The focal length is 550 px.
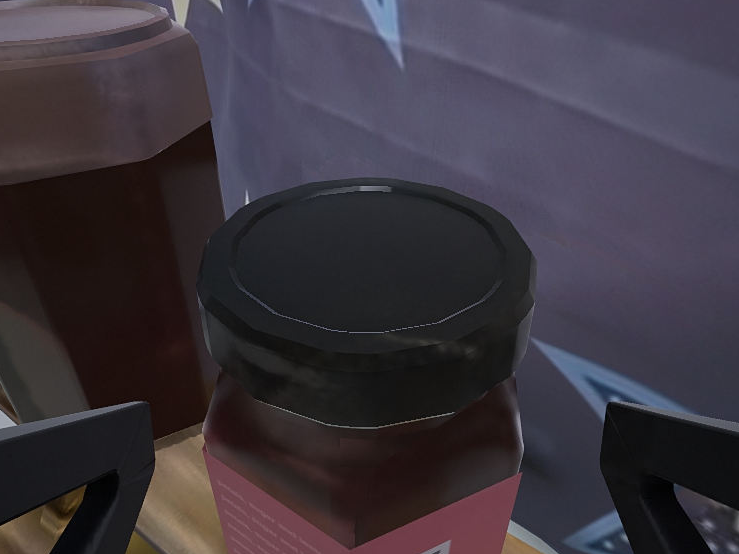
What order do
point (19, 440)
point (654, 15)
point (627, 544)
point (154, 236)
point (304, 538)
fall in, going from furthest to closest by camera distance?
point (627, 544), point (654, 15), point (154, 236), point (304, 538), point (19, 440)

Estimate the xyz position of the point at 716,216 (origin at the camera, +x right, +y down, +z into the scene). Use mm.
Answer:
(108, -19, 173)

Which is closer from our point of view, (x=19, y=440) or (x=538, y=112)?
(x=19, y=440)

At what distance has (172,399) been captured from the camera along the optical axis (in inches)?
6.07

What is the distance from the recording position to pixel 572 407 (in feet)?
0.823

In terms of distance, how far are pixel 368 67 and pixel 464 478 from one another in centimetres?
18.7

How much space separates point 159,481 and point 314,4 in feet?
0.659

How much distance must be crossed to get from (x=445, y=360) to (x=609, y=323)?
0.169 metres

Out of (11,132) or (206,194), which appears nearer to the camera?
(11,132)

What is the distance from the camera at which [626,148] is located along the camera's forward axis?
6.82 inches

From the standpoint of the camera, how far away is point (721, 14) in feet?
0.459

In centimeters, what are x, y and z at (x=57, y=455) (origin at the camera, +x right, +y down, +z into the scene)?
(-4.2, 2.4, 7.4)

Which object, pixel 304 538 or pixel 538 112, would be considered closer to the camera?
pixel 304 538

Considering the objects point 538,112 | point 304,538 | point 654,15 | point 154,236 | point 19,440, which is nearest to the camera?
point 19,440

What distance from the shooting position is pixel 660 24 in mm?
149

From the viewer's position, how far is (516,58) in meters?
0.180

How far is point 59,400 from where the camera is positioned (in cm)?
14.4

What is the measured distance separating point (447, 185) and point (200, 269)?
5.98 inches

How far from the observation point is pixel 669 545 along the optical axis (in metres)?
0.085

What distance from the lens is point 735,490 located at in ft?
0.230

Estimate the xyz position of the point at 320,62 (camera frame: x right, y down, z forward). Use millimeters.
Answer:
(-22, -98, 253)

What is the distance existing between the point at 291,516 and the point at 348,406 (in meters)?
0.030

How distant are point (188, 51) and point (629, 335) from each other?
0.607 feet
